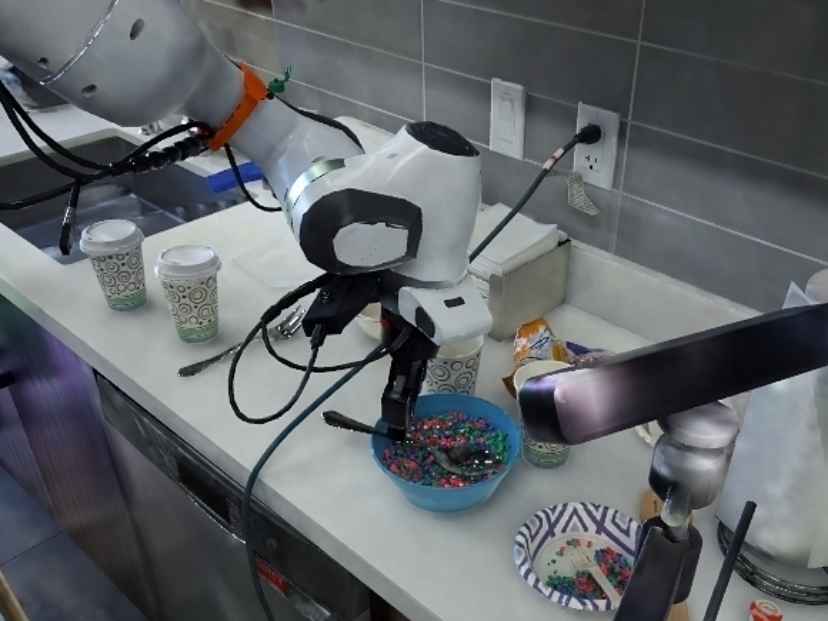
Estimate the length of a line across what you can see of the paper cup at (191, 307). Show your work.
Actual size ≈ 6.8 cm
Endpoints: (168, 308), (218, 306)
Apparent size = √((218 - 168)² + (308 - 306)²) = 50 px
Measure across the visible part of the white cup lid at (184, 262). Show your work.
Actual size ≈ 8.7 cm
Endpoints: (155, 266), (219, 258)
Apparent size = √((219 - 155)² + (266 - 258)²) = 64 px
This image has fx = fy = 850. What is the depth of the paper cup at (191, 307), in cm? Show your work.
Distance from the camera = focal length · actual size / apparent size = 850 · 6.8 / 50 = 115.6 cm
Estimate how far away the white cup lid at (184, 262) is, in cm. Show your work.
Distance from the camera = focal length · actual size / apparent size = 850 · 8.7 / 64 = 115.5 cm
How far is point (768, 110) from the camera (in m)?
1.04
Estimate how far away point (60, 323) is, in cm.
131.0
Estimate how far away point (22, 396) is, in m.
1.72
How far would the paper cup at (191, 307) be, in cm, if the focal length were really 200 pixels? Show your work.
Distance from the camera = focal length · actual size / apparent size = 200 · 6.8 / 50 = 27.2 cm
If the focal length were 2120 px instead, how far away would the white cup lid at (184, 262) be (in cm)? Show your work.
Distance from the camera = focal length · actual size / apparent size = 2120 · 8.7 / 64 = 288.2 cm
